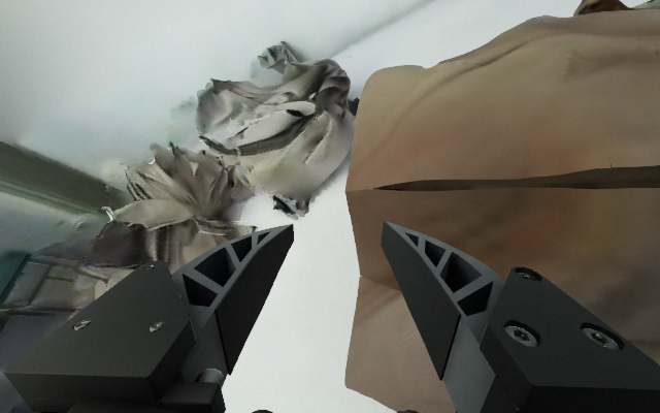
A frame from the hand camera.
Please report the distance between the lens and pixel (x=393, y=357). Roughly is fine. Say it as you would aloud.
Nine inches.

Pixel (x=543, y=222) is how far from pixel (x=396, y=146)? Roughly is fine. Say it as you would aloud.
Five inches.

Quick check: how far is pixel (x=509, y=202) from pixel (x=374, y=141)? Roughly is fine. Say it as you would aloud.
Five inches.

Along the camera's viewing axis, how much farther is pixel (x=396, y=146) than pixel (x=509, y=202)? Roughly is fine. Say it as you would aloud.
Two inches.

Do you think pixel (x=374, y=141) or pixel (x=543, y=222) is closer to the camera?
Pixel (x=543, y=222).

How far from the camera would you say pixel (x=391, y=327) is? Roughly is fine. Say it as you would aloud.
Nine inches.

